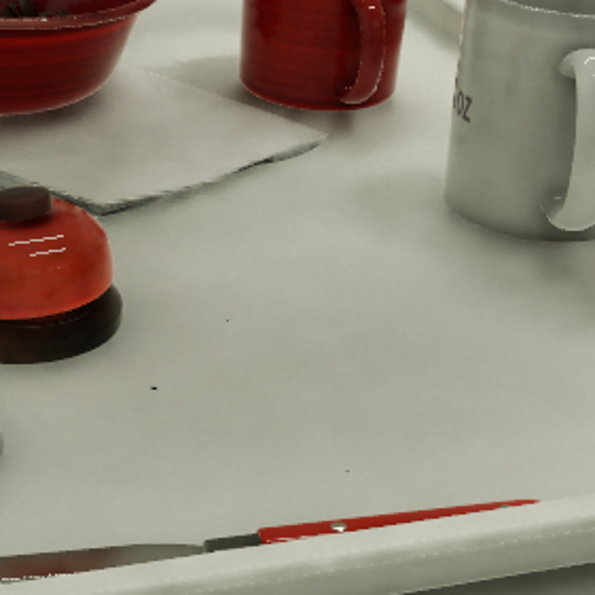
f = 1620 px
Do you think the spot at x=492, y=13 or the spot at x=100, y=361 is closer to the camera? the spot at x=100, y=361
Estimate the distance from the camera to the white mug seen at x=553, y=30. 621 millimeters
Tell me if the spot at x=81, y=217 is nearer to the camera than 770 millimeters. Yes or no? yes
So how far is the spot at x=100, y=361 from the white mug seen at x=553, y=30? 222 millimeters
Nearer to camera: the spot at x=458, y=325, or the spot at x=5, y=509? the spot at x=5, y=509
